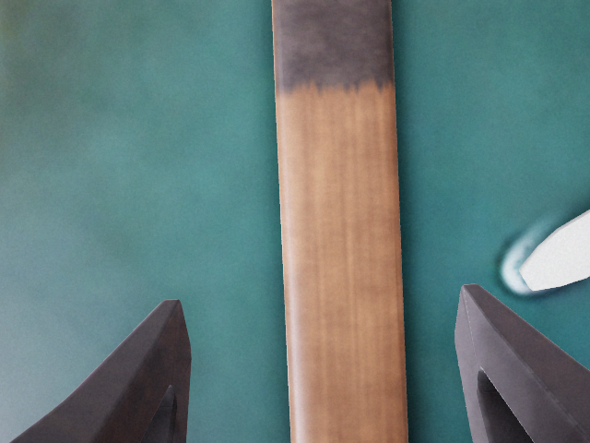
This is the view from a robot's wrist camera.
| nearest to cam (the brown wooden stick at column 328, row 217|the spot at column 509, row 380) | the spot at column 509, row 380 |
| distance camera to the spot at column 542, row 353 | 8.0 centimetres |
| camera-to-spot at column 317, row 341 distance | 13.5 centimetres |
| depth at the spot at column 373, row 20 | 13.4 centimetres |
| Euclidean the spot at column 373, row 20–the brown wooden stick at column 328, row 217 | 4.4 centimetres |
